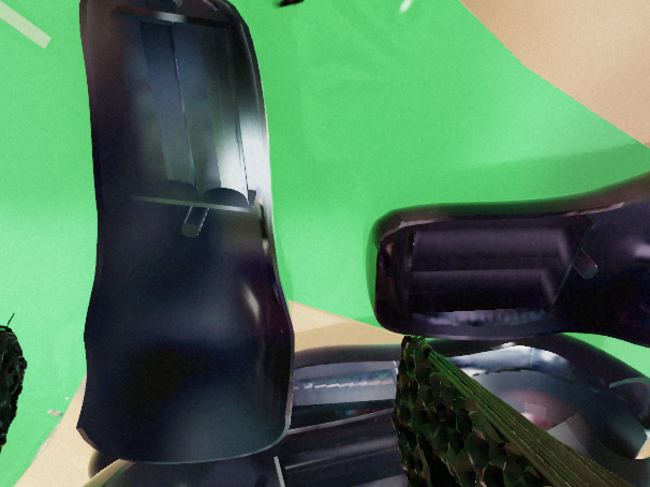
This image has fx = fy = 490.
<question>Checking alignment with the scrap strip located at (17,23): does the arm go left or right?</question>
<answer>left</answer>
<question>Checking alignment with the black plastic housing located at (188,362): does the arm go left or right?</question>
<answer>left</answer>
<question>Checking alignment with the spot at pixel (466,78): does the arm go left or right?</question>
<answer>right</answer>
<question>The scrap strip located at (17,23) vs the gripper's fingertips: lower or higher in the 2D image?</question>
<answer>higher</answer>
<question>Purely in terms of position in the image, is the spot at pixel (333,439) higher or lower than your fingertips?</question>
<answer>lower</answer>
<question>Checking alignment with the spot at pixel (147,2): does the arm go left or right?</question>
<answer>left</answer>
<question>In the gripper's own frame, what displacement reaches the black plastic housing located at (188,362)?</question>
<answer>left by 14 mm, down by 55 mm, forward by 51 mm</answer>
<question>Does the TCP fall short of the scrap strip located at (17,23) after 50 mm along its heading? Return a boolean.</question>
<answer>true</answer>
